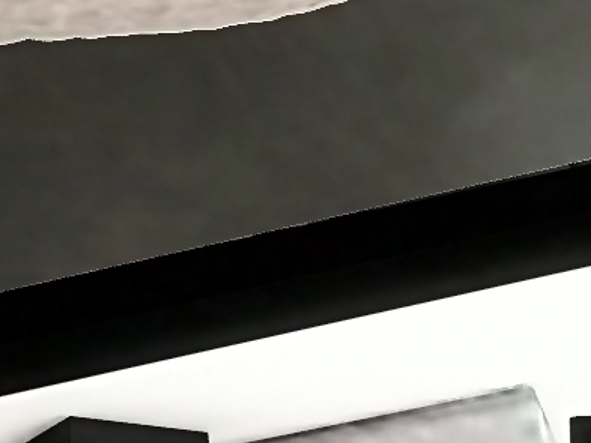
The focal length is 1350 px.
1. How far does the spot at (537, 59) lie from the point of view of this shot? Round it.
Roughly 33 cm from the viewpoint.
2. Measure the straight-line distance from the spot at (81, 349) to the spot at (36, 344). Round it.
My estimate is 3 cm.
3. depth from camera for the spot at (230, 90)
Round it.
The depth is 33 cm.
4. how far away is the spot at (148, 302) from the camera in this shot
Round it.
I'd estimate 81 cm.
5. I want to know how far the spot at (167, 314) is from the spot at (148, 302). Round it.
roughly 8 cm
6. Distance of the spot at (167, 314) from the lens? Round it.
Estimated at 73 cm.
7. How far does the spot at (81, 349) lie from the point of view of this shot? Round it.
Its depth is about 74 cm.
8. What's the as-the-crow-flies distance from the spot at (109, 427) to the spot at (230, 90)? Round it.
They're about 50 cm apart.
